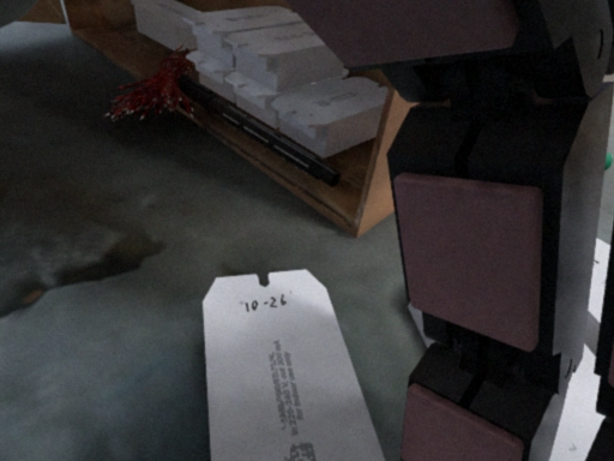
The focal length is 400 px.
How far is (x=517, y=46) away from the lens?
0.044m

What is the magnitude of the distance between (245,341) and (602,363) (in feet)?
0.269

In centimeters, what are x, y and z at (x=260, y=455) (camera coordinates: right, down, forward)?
(-1.0, 5.1, 9.3)

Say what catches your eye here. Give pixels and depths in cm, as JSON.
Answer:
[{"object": "black marker", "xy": [280, 148], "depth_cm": 22.0}]

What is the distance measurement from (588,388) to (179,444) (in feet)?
0.383

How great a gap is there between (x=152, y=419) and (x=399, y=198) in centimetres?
9.8

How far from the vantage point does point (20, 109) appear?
0.788 feet

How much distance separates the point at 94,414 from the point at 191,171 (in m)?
0.128

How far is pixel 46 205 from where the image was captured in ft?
0.592

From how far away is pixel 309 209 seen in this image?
20.1cm

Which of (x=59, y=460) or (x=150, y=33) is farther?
(x=150, y=33)

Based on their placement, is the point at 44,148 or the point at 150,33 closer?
the point at 44,148

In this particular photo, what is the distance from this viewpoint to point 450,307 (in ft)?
0.246

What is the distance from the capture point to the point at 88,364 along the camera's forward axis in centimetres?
12.8

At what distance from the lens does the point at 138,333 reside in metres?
0.138

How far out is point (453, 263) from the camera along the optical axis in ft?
0.227

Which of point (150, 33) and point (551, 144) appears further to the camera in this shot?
point (150, 33)

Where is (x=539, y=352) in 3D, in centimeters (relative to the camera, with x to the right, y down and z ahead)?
(4.3, 2.2, 7.4)
